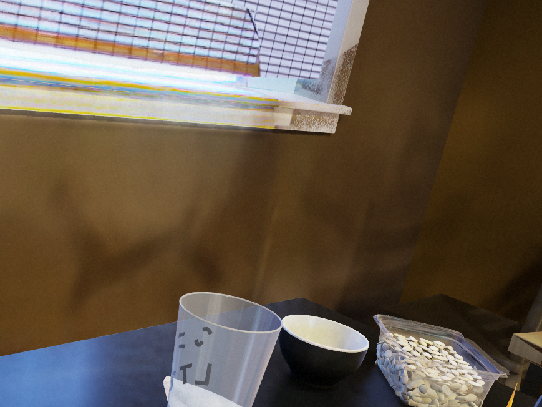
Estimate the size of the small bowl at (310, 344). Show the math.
Actual span ≈ 10.3 cm
Edges: (279, 341), (360, 364)
Apparent span = √((360 - 279)² + (364 - 341)²) = 84 px
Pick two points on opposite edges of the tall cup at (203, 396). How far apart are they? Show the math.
Actual span ≈ 7.4 cm
Edges: (169, 392), (253, 402)
Apparent span = √((253 - 169)² + (402 - 392)²) = 85 px
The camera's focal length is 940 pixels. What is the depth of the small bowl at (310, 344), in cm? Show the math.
Distance = focal length · actual span / apparent span = 940 · 10.3 / 84 = 115.3 cm
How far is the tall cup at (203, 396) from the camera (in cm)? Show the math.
Distance = focal length · actual span / apparent span = 940 · 7.4 / 85 = 81.8 cm
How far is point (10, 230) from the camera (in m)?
1.831
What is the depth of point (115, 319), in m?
2.170
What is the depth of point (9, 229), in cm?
182.6
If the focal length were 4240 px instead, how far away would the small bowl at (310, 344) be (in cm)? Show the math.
Distance = focal length · actual span / apparent span = 4240 · 10.3 / 84 = 519.9 cm
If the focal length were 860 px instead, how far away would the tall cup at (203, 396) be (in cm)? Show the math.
Distance = focal length · actual span / apparent span = 860 · 7.4 / 85 = 74.9 cm
